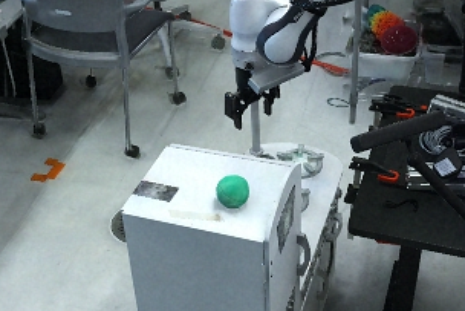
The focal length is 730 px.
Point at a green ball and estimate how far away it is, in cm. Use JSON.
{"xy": [237, 196], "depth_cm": 141.2}
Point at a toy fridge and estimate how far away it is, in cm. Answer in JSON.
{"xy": [289, 213], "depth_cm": 147.7}
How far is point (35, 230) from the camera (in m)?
2.71
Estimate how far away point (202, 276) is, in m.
1.48
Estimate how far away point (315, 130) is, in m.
3.04
